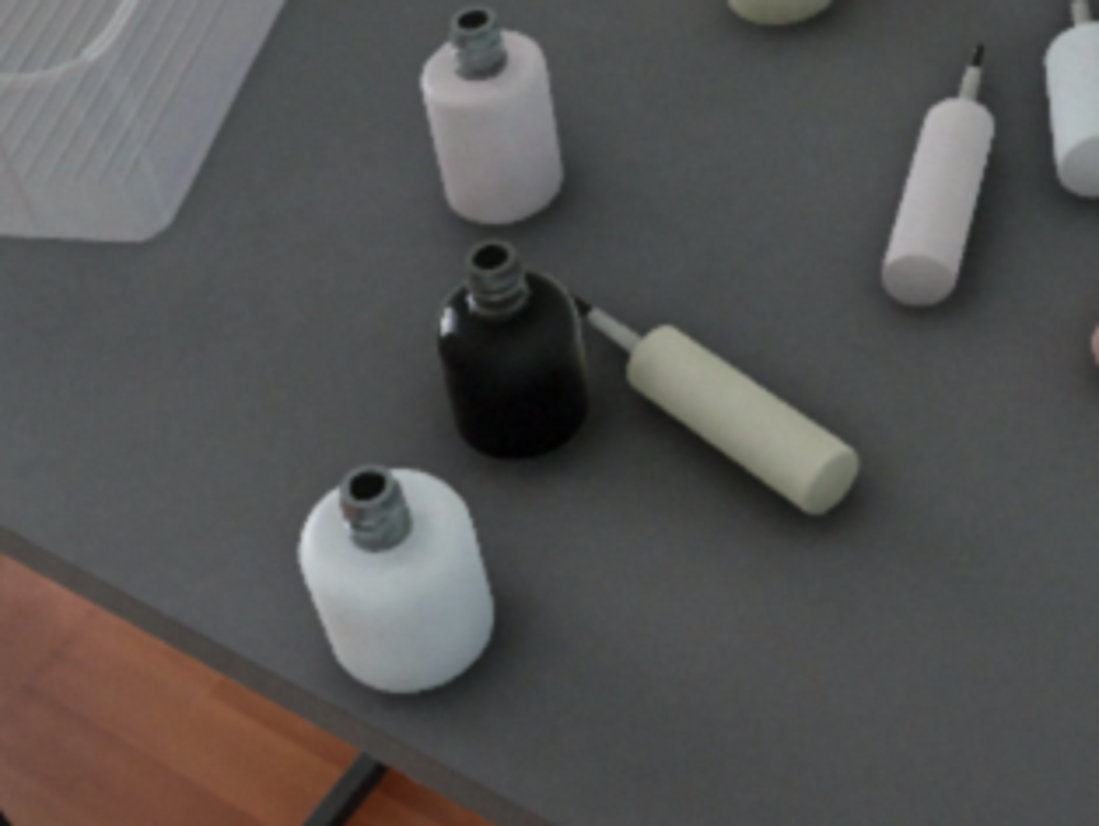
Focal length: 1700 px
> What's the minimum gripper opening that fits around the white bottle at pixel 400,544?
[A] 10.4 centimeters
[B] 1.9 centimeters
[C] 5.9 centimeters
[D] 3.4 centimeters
D
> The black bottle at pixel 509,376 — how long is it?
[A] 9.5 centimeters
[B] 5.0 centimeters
B
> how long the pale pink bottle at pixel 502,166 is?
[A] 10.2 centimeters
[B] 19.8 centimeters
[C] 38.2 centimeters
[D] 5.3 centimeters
D
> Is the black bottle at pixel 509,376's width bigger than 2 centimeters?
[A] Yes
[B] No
A
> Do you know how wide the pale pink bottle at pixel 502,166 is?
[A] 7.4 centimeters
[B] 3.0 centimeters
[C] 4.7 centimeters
B
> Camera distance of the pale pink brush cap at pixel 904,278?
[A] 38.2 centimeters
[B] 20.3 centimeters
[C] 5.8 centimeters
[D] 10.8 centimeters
A
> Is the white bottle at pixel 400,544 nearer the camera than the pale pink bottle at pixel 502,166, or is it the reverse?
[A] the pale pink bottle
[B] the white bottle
B
